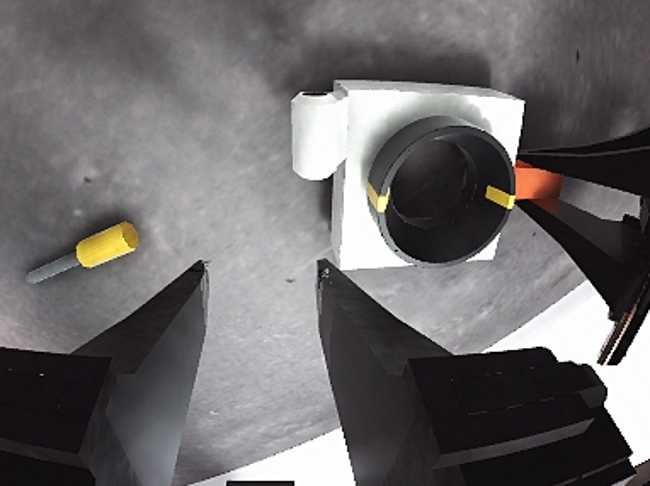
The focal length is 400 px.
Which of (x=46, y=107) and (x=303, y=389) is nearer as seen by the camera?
(x=46, y=107)

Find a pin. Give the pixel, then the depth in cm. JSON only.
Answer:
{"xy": [126, 237], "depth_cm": 17.9}

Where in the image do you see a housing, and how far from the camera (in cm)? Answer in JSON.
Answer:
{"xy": [339, 118], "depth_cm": 14.0}

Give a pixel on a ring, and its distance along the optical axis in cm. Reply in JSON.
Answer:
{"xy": [426, 238], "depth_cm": 17.5}

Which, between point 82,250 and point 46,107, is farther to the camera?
point 82,250

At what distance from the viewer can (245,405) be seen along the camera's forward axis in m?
0.272

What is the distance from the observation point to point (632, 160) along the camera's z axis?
0.431 feet

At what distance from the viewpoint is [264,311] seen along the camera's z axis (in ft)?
0.754

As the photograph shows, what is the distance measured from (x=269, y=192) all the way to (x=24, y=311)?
18.0cm

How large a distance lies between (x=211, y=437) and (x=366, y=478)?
0.252 m

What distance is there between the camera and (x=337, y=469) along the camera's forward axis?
0.326 metres

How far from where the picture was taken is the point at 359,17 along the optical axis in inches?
6.22

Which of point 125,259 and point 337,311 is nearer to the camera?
point 337,311

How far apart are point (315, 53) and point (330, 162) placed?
6.0 centimetres

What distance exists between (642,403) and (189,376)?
0.576 metres

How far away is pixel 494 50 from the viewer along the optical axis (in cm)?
17.2

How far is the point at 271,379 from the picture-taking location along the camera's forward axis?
26.0cm

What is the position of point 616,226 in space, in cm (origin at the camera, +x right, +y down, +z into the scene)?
(15.7, -0.8, 17.8)

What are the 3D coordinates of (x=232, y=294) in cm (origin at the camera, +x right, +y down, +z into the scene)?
(-5.2, 2.9, 22.1)

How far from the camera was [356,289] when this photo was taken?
0.342ft
